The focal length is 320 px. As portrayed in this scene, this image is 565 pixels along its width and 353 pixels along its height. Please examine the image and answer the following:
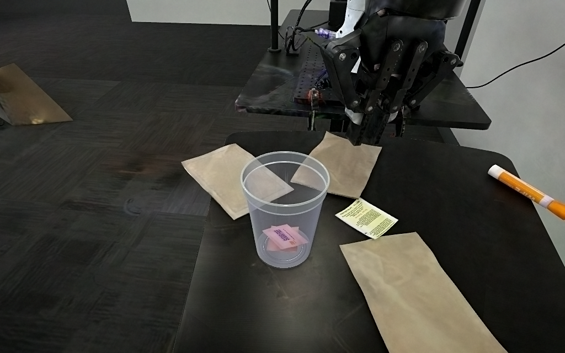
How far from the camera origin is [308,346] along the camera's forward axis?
30.8 centimetres

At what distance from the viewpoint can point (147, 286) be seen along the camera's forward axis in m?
1.490

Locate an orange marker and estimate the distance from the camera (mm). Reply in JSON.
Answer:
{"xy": [532, 192], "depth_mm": 472}

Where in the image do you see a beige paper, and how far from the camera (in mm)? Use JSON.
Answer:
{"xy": [406, 286], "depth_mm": 359}

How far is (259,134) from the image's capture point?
621 mm

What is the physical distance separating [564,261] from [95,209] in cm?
227.0

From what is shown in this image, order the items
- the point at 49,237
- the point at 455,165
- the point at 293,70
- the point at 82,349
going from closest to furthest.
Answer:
the point at 455,165, the point at 293,70, the point at 82,349, the point at 49,237

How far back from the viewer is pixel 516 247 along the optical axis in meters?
0.407

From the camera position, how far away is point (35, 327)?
133.8 cm

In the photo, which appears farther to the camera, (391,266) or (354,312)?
(391,266)

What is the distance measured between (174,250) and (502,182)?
4.921 ft

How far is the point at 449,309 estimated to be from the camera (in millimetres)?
338

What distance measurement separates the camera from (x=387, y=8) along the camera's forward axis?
0.781 ft

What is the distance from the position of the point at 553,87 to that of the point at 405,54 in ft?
5.007

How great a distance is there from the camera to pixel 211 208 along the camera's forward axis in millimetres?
456

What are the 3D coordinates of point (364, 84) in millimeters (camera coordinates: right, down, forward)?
(76, -86, 301)

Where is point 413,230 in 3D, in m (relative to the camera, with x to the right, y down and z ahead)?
(0.173, 0.071, 0.429)

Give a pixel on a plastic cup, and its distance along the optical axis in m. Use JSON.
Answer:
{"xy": [270, 191], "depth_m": 0.393}

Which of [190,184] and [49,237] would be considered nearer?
[49,237]

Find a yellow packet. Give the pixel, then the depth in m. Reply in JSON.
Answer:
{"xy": [358, 220], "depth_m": 0.436}

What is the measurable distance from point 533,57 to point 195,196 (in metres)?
1.895
